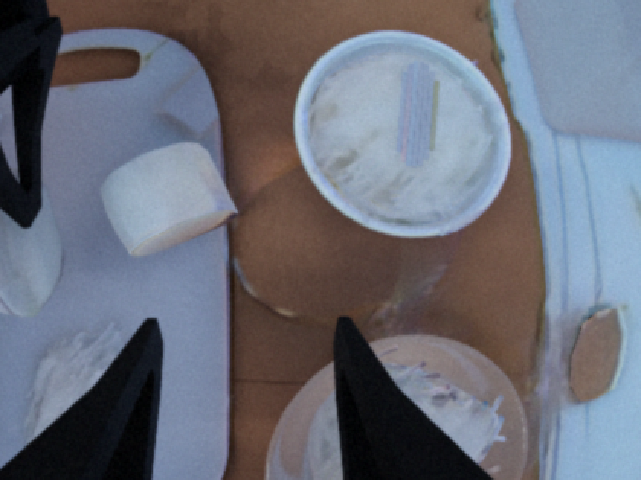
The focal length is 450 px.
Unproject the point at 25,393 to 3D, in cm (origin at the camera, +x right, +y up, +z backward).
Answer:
(-16.8, -9.6, -21.0)

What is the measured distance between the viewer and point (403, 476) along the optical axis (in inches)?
2.82

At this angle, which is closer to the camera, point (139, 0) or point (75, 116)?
point (75, 116)

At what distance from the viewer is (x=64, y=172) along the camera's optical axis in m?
0.238

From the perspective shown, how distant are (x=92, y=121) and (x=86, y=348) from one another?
14.0cm

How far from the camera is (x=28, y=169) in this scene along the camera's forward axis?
0.469 feet

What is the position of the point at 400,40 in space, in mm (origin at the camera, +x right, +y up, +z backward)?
(47, 109, -228)

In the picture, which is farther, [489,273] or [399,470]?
[489,273]

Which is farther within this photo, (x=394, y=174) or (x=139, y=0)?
(x=139, y=0)

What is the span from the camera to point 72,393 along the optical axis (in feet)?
0.658

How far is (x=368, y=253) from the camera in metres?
0.249

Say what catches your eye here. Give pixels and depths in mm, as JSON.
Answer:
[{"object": "shredded food", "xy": [446, 183], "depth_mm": 211}, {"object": "small brown slab", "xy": [600, 372], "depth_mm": 241}]

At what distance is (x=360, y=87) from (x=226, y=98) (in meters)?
0.095

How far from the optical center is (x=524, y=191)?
0.858ft

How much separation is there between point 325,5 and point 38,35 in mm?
217

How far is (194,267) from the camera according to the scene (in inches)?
9.22

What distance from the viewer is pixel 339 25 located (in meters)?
0.278

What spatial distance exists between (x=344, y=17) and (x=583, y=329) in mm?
259
